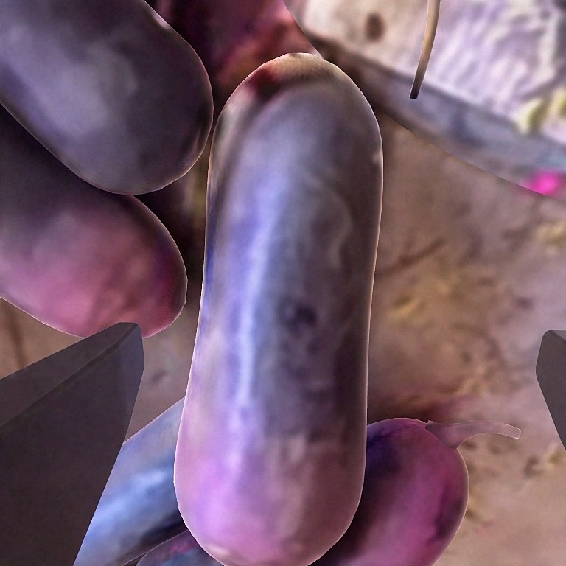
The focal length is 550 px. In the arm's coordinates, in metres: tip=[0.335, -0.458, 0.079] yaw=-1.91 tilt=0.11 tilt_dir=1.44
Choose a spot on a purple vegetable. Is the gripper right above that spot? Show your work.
Purple vegetable: pixel (278, 443)
Going straight down, the gripper lands at: (347, 230)
Error right in the picture ≈ -0.018 m
Error up in the picture ≈ -0.061 m
Picture right, in the arm's axes = (cos(yaw), sin(yaw)) = (cos(-1.91), sin(-1.91)) = (-0.333, -0.943)
Picture up, in the arm's axes = (-sin(yaw), cos(yaw)) = (0.943, -0.333)
Move = error right · picture right + error up · picture up = -0.018 · (-0.333, -0.943) + (-0.061) · (0.943, -0.333) = (-0.052, 0.037) m
Target = tip + move = (0.335, -0.458) + (-0.052, 0.037) = (0.283, -0.421) m
Distance to move = √((-0.052)² + 0.037²) = 0.064 m
Lined up (within 0.02 m)? 0.064 ≥ 0.02, so no
